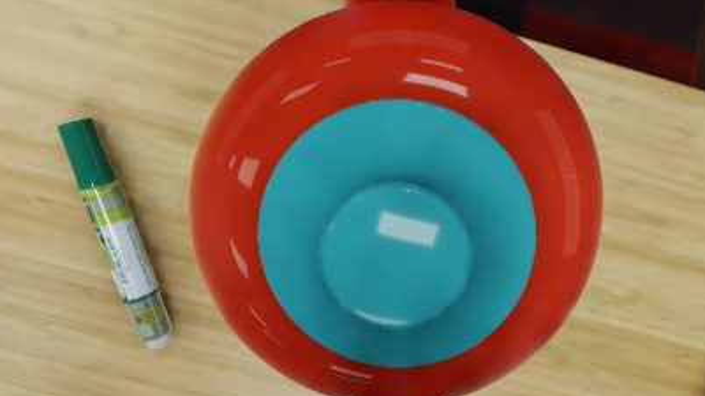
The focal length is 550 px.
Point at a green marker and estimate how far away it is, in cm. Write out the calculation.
Position in the image: (145, 286)
Endpoints: (99, 186), (160, 348)
Size in the image = sqrt((160 - 99)**2 + (348 - 186)**2) = 173 px
Real size ~ 9.7 cm
Distance = focal length * real size / size in the image = 550 * 9.7 / 173 = 30.8 cm
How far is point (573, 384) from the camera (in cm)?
33.4
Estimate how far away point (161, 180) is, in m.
0.31
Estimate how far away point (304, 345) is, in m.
0.12
